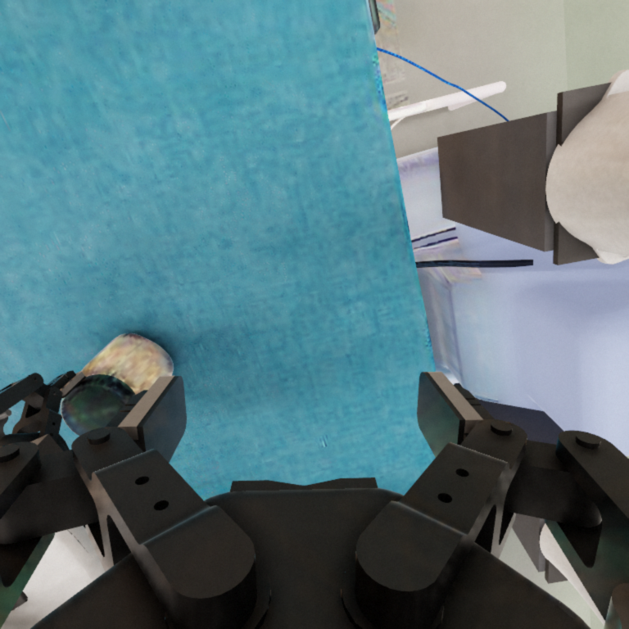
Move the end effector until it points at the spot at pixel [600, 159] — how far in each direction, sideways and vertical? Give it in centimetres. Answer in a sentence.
Aligning the claw with the spot at pixel [600, 159] in the gripper's own frame takes 26.5 centimeters to the right and 10.9 centimeters up.
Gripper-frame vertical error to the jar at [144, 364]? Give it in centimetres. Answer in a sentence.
The gripper's vertical error to the jar at [144, 364], expressed in its own frame, is 9.0 centimeters down.
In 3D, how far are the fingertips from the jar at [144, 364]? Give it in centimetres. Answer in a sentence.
The jar at [144, 364] sits 31.5 centimeters from the gripper's fingertips.
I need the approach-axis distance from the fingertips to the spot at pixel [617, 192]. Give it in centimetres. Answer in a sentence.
Projected onto the approach axis, the distance from the fingertips to the spot at pixel [617, 192] comes to 20.5 centimeters.
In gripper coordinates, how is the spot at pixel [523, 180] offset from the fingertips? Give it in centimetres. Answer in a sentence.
The TCP reaches the spot at pixel [523, 180] after a tool-frame translation of 25.4 centimeters to the right, 9.8 centimeters up and 33.1 centimeters forward.
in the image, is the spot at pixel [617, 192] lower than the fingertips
No.
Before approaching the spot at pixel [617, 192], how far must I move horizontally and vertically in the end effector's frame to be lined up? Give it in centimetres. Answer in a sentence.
The in-plane displacement from the gripper axis to the spot at pixel [617, 192] amounts to 26.8 centimeters to the right and 8.0 centimeters up.
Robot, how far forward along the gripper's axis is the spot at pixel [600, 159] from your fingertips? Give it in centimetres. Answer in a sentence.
For the fingertips to be even with the spot at pixel [600, 159], the arm must advance 22.8 centimeters.
